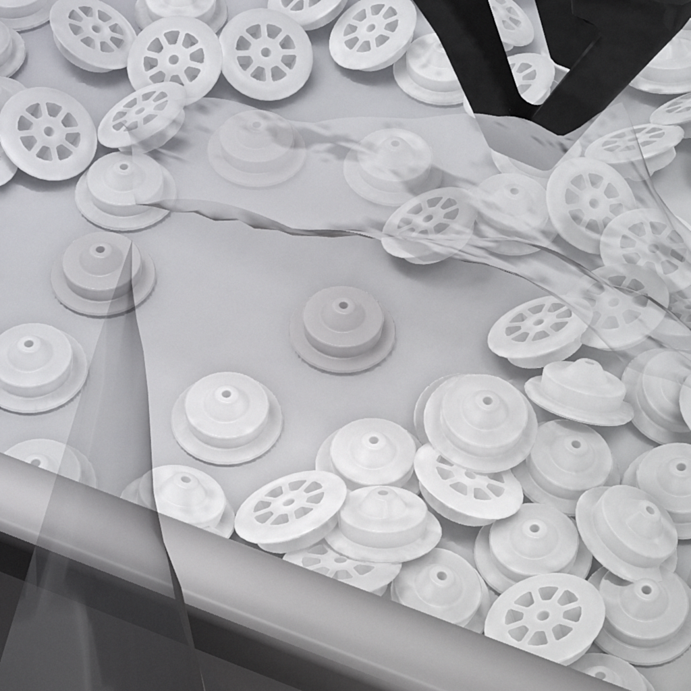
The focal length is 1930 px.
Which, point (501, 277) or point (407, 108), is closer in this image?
point (501, 277)

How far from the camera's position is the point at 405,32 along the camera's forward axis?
22.19 inches

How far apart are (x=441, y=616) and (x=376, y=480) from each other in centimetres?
4.1

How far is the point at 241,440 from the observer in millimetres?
481

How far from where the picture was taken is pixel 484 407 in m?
0.47

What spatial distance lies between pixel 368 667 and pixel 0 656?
110mm

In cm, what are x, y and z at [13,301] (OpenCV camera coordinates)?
(-8.8, -1.2, 51.4)

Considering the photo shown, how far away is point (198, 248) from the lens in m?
0.53

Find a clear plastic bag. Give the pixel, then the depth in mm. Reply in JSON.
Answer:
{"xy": [514, 177], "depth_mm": 283}

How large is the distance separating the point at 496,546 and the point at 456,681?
0.14 meters

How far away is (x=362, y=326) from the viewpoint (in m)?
0.50

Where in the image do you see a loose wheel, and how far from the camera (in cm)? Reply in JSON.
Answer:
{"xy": [42, 136], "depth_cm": 53.8}

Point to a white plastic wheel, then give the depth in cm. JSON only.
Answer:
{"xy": [322, 330], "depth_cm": 50.2}

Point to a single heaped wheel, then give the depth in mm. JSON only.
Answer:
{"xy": [463, 417], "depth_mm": 469}

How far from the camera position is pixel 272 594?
0.33 m

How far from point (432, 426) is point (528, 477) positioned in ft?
0.09

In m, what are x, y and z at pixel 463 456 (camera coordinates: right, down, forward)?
(0.029, 0.027, 0.469)

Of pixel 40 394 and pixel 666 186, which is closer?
pixel 40 394

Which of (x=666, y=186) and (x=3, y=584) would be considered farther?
(x=666, y=186)

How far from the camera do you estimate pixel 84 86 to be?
22.33 inches

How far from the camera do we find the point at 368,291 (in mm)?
521
